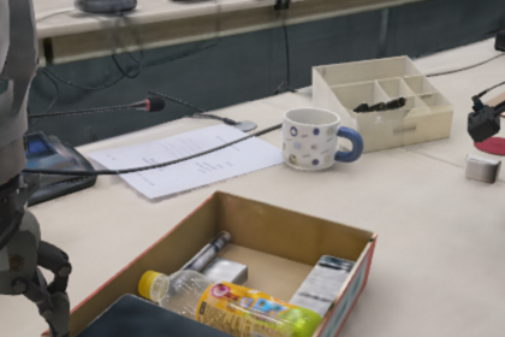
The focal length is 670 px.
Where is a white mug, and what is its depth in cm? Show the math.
Pixel: (319, 130)
Edge pixels: (281, 138), (361, 138)
Size in the image = 361 - 281 = 80 px
Actual size ≈ 13.4 cm
Depth = focal length * actual size / size in the image = 670 * 13.4 / 80 = 112.2 cm
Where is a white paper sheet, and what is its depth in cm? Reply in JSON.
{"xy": [247, 151], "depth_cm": 119.9}
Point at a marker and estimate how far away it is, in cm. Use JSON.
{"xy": [198, 260], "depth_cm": 82.6}
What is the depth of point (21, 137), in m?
0.41
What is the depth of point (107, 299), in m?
0.70
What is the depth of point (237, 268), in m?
0.80
